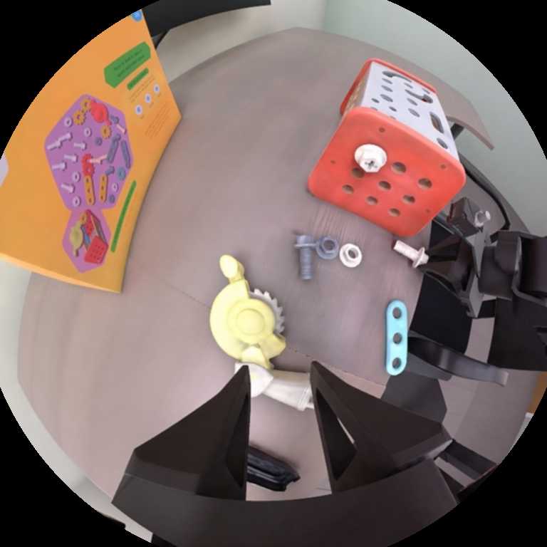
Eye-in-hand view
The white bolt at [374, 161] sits 15 centimeters from the camera.
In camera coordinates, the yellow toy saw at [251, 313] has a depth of 20 centimeters.
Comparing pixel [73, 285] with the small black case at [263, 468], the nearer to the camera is the small black case at [263, 468].
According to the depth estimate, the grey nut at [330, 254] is 26 centimeters from the camera.
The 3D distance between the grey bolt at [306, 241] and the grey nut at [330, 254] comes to 4 centimeters.
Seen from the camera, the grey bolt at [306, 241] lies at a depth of 24 centimeters.
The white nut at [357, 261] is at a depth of 25 centimeters.
